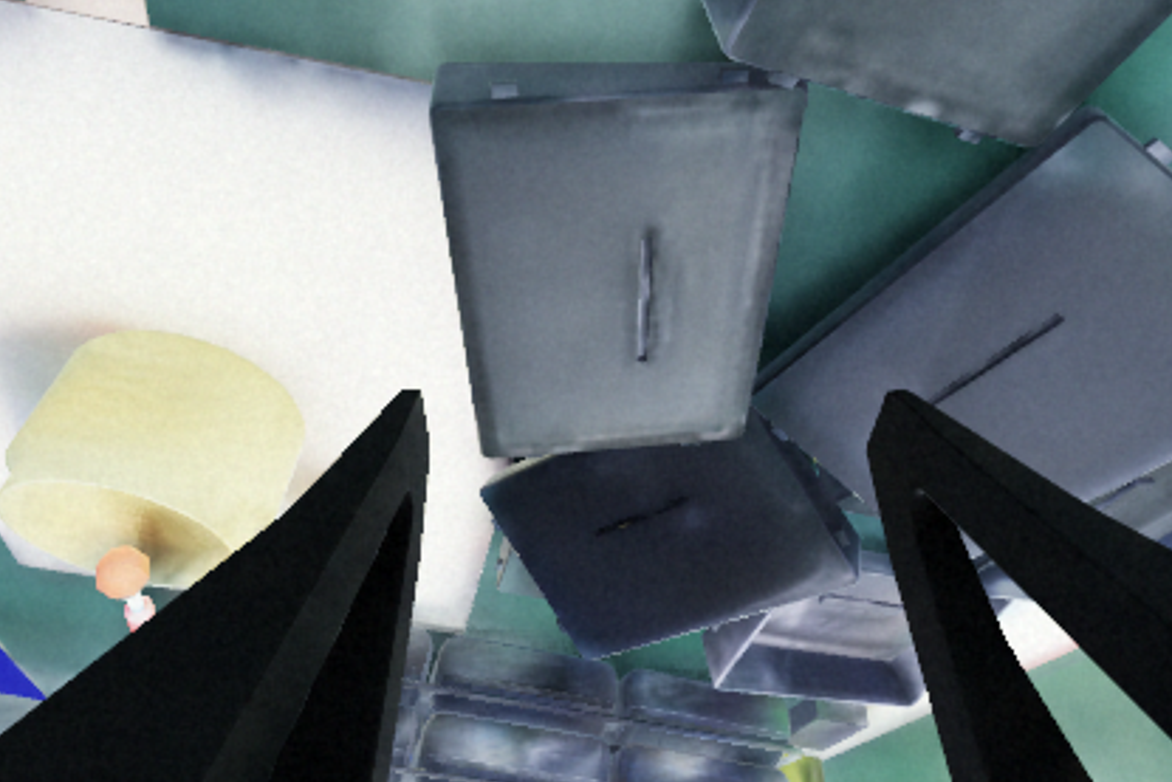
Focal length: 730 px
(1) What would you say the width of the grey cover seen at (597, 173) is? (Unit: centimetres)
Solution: 5.6cm
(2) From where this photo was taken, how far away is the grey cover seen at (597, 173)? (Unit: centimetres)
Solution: 11.3cm
